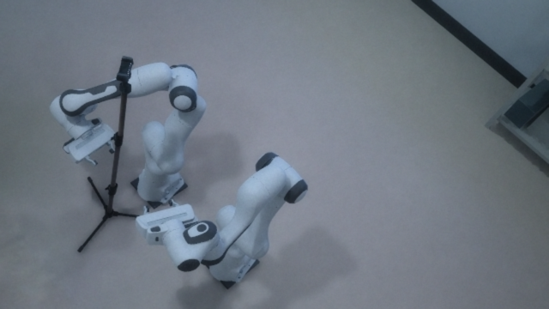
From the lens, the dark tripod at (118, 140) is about 2.18 meters away.
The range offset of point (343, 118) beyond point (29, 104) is 0.54 meters.
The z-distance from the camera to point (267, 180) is 2.06 meters.
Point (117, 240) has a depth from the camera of 2.60 meters.
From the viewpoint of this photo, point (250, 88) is 3.33 meters away.
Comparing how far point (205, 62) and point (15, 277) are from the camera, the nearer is point (15, 277).
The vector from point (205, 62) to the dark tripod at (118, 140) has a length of 1.27 meters.
